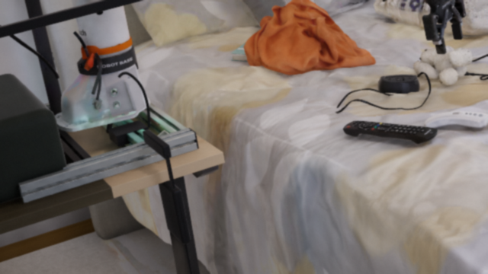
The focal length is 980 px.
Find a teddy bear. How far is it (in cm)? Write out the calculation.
Position in the image: (431, 59)
Opposite edges: (421, 53), (466, 71)
Apparent size = √((466 − 421)² + (71 − 53)²) = 48 px
Physical size ≈ 12.4 cm
Depth = focal length × physical size ÷ apparent size = 980 × 12.4 ÷ 48 = 253.2 cm
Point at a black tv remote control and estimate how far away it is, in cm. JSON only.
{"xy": [383, 131], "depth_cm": 207.4}
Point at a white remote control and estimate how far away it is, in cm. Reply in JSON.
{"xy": [438, 122], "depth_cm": 209.5}
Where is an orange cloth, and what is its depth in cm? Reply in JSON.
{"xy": [313, 31], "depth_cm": 265.4}
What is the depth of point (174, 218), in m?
2.031
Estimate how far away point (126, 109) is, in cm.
222.0
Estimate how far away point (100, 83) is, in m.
2.157
